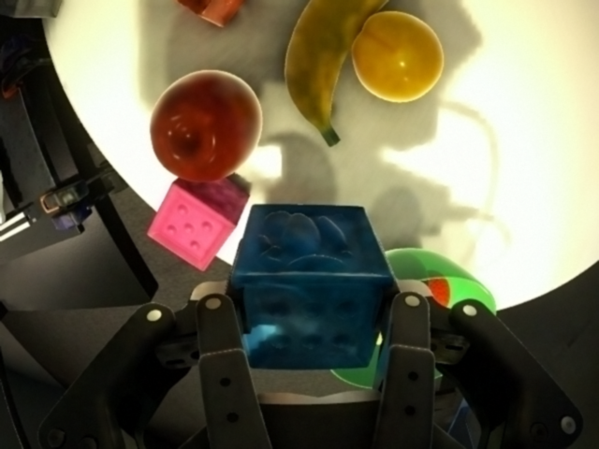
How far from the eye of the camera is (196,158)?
0.15 metres

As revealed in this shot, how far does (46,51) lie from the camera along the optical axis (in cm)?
23.6

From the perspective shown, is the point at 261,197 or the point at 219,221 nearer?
the point at 219,221

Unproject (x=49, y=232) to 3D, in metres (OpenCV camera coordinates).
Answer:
(-0.392, 0.012, 0.341)

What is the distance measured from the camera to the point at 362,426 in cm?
5.3

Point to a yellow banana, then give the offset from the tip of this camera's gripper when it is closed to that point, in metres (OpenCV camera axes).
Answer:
[313,96], offset (0.004, -0.092, 0.040)

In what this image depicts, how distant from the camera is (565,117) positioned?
0.615 feet

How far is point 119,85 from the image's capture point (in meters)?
0.19

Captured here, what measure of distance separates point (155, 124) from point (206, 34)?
90 mm

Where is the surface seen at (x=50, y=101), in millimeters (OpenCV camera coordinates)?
(-321, -158, 256)

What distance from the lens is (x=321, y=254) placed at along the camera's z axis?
4.25 inches

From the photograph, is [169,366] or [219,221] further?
[219,221]

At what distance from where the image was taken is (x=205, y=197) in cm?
19.8

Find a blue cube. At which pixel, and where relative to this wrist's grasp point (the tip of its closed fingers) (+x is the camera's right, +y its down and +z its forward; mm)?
[317,313], offset (2, 19, -30)

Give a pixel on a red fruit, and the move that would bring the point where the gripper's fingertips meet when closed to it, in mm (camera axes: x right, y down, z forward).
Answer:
(211, 106), offset (-51, -76, 13)

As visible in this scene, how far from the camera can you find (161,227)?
203 mm

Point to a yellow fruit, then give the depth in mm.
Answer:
(415, 53), 136 mm

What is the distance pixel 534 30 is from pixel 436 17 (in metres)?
0.10

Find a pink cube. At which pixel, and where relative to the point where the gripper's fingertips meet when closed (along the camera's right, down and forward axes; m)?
[178, 228], offset (-0.094, -0.009, 0.073)

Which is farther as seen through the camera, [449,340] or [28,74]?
[28,74]

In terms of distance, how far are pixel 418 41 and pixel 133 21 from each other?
0.21m

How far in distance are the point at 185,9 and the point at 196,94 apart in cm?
9.8
